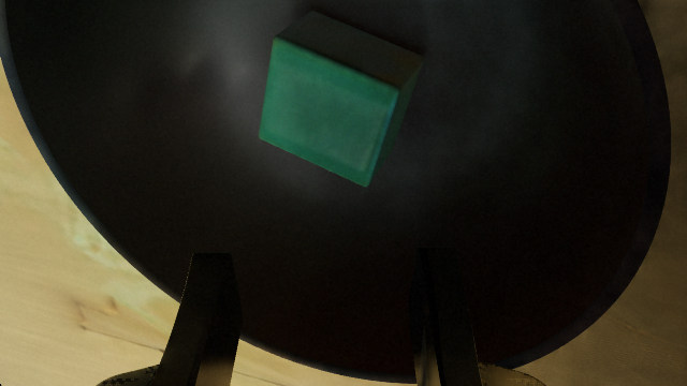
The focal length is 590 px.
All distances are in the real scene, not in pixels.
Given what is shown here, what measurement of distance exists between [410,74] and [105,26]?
93 mm

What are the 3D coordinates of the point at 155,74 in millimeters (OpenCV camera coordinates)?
(-64, -40, 198)

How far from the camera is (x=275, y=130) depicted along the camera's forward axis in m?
0.18

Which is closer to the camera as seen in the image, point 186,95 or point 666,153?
point 666,153

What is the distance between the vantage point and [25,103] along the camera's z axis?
0.17 metres

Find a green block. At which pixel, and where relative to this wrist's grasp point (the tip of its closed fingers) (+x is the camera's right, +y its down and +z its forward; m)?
(338, 91), offset (0.002, -0.047, 0.047)

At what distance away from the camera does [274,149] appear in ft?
0.72

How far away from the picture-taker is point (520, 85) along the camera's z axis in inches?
6.72

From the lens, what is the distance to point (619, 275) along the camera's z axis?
128 mm

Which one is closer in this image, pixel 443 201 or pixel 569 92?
pixel 569 92

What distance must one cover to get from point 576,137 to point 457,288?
0.248 feet

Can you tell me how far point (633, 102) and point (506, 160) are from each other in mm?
71

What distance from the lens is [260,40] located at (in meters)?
0.20

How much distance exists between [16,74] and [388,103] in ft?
0.34

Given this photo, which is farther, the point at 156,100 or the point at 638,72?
the point at 156,100

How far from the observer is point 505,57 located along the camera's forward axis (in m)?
0.17

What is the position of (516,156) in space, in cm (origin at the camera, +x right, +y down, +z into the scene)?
(5.4, -1.1, 18.1)

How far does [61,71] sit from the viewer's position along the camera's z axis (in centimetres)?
17.3
